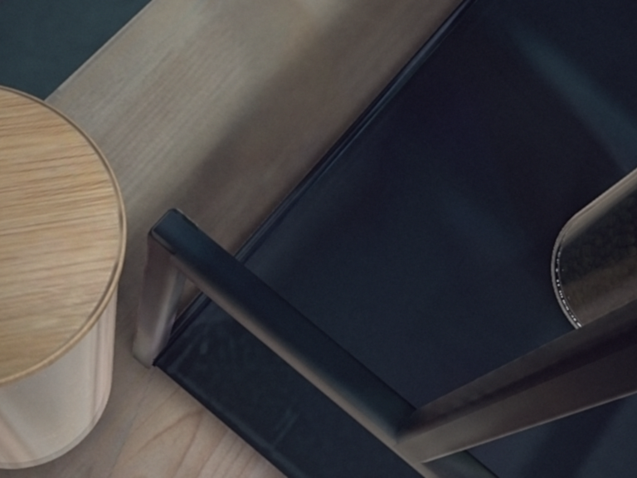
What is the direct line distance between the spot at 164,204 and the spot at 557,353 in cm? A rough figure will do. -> 25 cm
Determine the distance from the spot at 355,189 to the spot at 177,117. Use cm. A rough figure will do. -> 8 cm
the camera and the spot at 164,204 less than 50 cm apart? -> yes
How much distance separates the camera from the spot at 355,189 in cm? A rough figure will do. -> 38 cm
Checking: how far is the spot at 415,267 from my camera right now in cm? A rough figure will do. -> 37 cm
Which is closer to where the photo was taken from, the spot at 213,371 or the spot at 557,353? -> the spot at 557,353
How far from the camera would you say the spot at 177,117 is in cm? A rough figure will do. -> 39 cm
